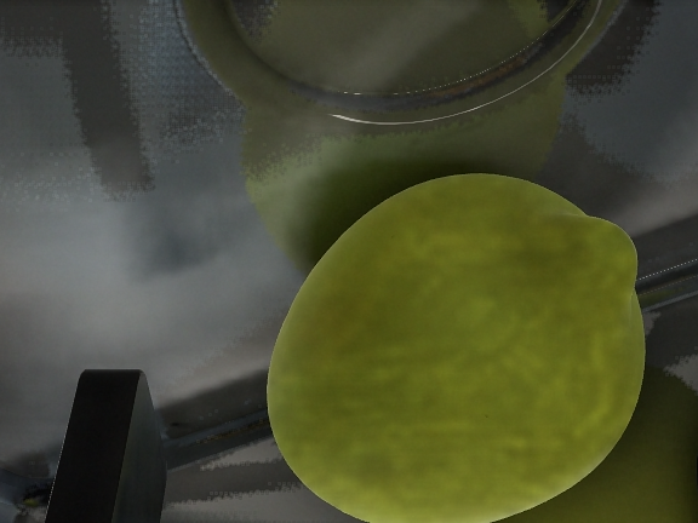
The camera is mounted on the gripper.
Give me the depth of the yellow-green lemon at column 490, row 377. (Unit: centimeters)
roughly 10.7 cm
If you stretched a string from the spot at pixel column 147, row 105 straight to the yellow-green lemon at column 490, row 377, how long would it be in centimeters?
roughly 4.5 cm
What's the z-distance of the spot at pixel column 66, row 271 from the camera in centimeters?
roughly 13.8 cm
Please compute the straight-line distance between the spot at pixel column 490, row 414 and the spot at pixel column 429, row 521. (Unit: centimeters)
roughly 2.0 cm
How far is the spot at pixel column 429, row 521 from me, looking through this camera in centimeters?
roughly 12.1 cm
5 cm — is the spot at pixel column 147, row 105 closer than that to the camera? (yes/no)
no
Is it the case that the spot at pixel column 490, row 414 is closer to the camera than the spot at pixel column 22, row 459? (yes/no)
yes
